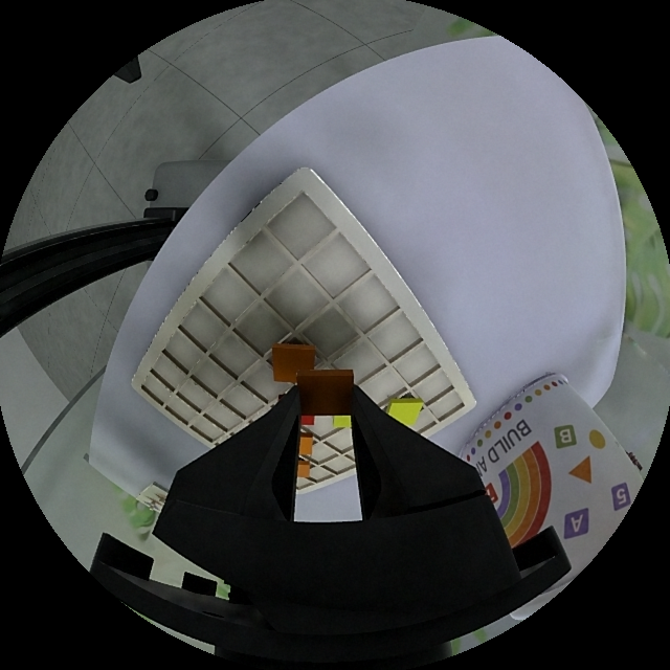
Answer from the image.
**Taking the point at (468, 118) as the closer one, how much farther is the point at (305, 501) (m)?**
Looks like 0.178 metres.

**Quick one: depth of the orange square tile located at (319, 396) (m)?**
About 0.108 metres from the camera.

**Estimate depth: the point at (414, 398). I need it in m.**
It's about 0.166 metres away.

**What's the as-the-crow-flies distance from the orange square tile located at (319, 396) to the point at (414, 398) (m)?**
roughly 0.090 metres

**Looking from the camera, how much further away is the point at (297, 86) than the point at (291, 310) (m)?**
0.370 metres.

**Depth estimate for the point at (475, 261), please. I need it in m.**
Roughly 0.127 metres.

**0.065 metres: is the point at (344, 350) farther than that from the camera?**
Yes.

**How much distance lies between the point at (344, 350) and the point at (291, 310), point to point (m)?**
That's roughly 0.040 metres.

